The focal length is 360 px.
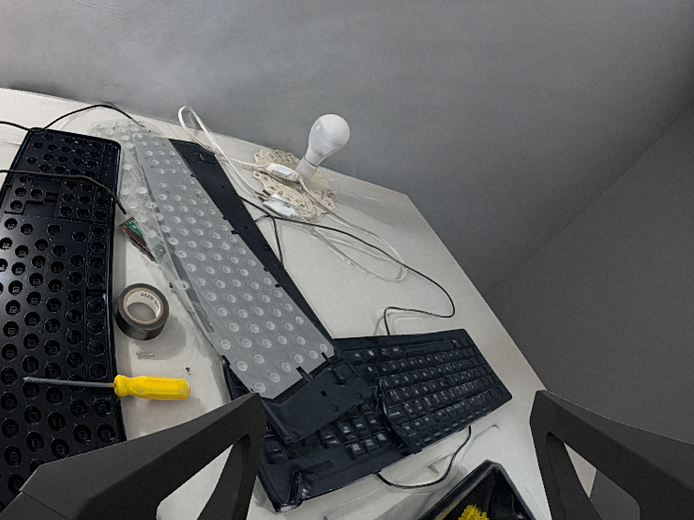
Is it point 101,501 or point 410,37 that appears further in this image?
point 410,37

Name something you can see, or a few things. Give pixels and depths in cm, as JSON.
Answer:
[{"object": "translucent keyboard membrane", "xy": [264, 362], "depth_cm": 31.8}, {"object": "yellow screwdriver", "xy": [136, 387], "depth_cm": 23.1}]

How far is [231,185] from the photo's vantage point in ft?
1.627

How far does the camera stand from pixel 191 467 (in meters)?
0.069

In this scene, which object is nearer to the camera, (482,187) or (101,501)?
(101,501)

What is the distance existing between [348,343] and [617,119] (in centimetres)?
147.8

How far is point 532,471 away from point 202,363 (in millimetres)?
509

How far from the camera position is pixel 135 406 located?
0.241 m

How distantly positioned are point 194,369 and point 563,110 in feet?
3.878

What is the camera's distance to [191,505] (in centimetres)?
21.2

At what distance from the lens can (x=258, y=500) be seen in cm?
24.5

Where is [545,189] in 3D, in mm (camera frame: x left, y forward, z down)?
(-836, 1371, -307)

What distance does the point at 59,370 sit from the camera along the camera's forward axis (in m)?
0.207

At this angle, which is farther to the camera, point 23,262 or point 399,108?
point 399,108

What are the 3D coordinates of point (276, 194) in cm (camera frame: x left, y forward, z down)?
(10.9, 54.3, -9.9)

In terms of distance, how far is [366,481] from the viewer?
313 mm

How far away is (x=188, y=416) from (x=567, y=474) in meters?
0.277

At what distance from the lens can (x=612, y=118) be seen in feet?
3.638
